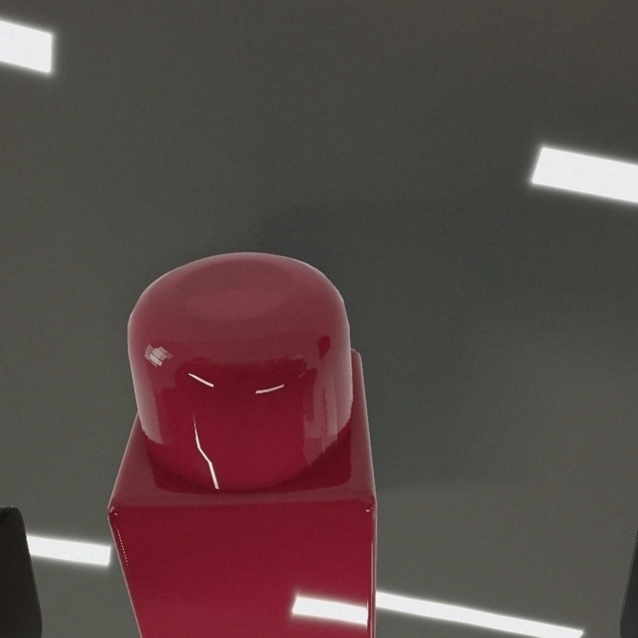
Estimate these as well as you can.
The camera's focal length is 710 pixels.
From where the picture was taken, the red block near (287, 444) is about 3 inches away.
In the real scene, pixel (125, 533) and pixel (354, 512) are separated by 1 inch, point to point.
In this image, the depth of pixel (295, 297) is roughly 3 inches.
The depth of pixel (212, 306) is 3 inches.
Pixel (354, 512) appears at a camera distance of 3 inches.
